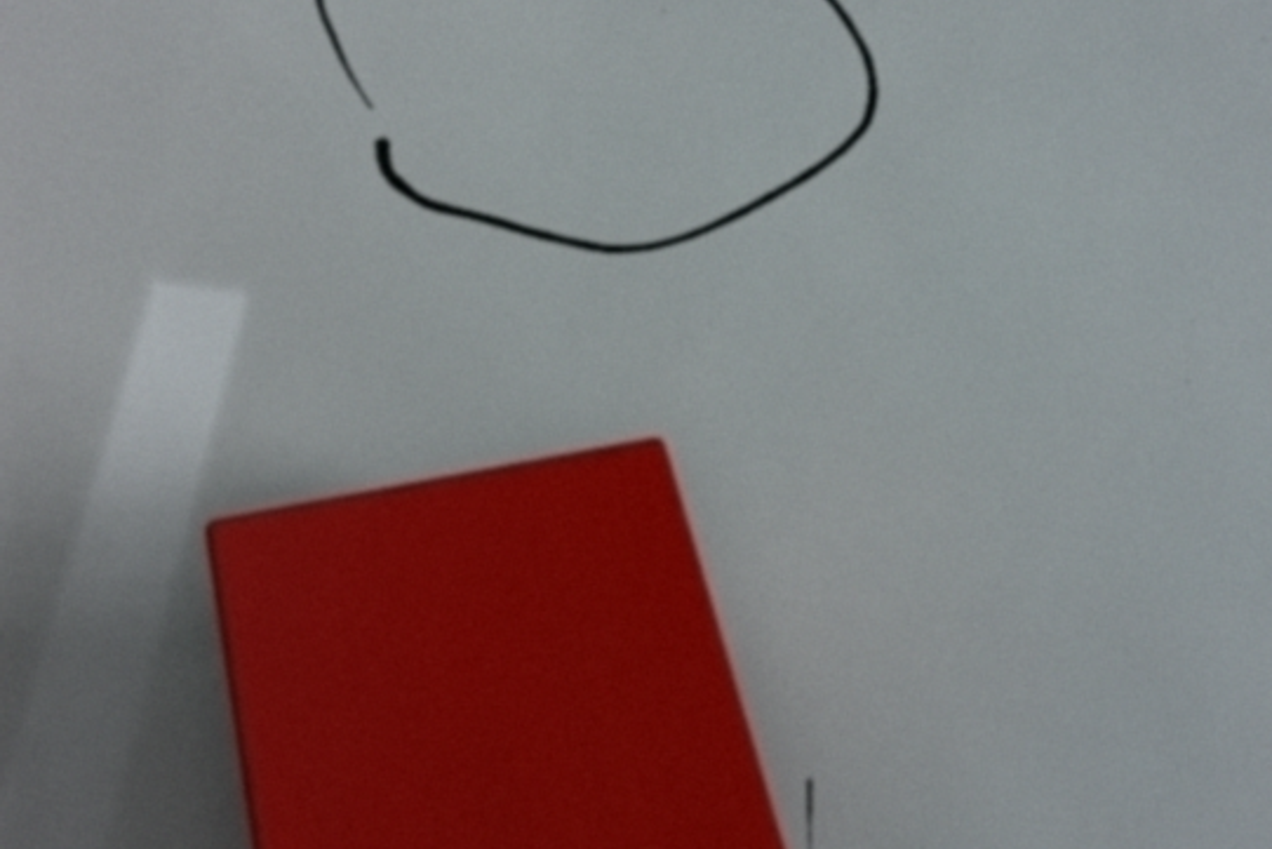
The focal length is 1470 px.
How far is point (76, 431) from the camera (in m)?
0.206
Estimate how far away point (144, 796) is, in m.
0.186
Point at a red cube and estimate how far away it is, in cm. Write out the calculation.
Location: (530, 734)
Edges: (244, 793), (742, 699)
Size in pixels = √((742 − 244)² + (793 − 699)²) = 507 px
Actual size ≈ 4.9 cm
Depth = focal length × actual size ÷ size in pixels = 1470 × 4.9 ÷ 507 = 14.2 cm
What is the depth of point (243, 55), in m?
0.241
